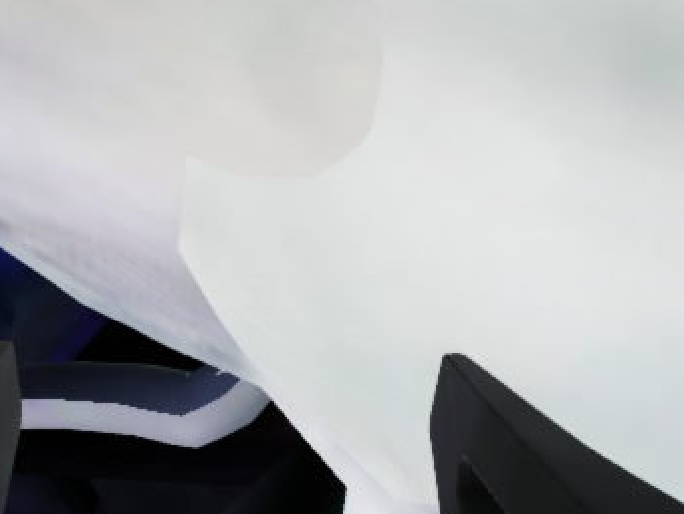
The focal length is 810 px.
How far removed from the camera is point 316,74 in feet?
0.454

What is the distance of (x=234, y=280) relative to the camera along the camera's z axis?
0.177 m

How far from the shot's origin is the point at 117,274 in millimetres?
218

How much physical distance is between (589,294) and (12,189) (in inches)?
5.84

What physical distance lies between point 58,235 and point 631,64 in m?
0.156

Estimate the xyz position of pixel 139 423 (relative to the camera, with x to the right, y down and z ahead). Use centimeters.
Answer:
(-11.0, 9.0, 43.5)

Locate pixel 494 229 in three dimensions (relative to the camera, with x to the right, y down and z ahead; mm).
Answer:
(27, -5, 148)

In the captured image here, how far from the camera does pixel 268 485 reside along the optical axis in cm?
28.6

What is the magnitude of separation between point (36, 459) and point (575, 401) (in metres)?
1.345

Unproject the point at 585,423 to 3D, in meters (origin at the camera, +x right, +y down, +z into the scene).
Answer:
(0.048, 0.033, 0.167)

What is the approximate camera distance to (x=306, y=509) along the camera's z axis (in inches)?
10.71

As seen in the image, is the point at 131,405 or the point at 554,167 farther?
the point at 131,405

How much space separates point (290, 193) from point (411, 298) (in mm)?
32

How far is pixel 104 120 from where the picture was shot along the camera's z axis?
16.4cm

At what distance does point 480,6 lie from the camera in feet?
0.408

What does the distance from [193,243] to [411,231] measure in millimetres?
50

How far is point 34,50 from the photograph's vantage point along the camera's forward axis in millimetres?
158

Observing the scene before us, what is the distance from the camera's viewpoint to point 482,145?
0.138 m

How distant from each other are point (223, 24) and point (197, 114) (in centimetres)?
2.1
